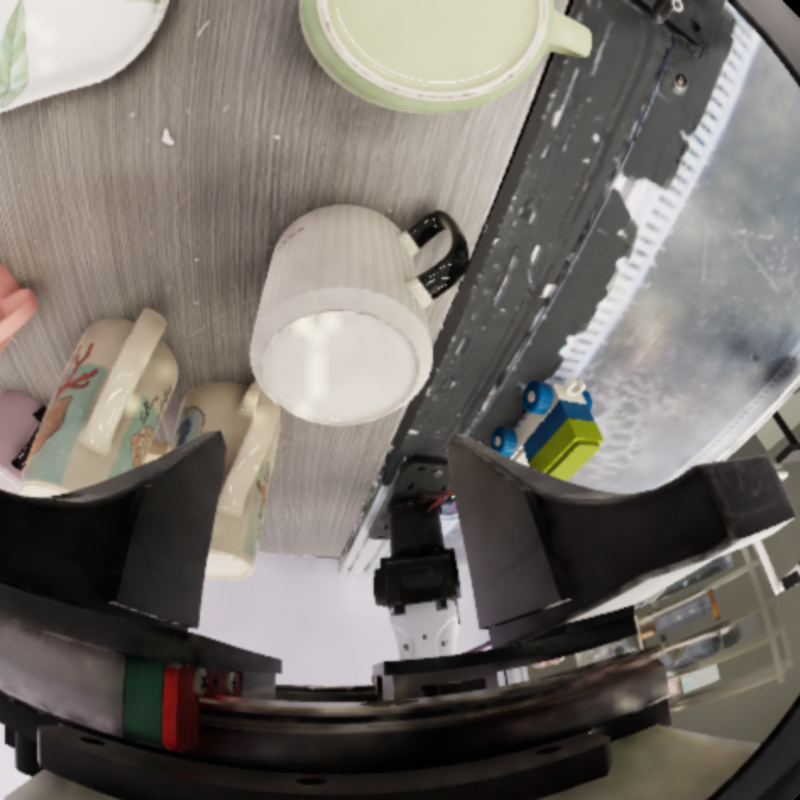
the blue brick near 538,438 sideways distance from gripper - Right: 16.0cm
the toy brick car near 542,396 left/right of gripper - Right
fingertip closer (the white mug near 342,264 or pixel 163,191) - The white mug near 342,264
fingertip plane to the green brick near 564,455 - 6.0cm
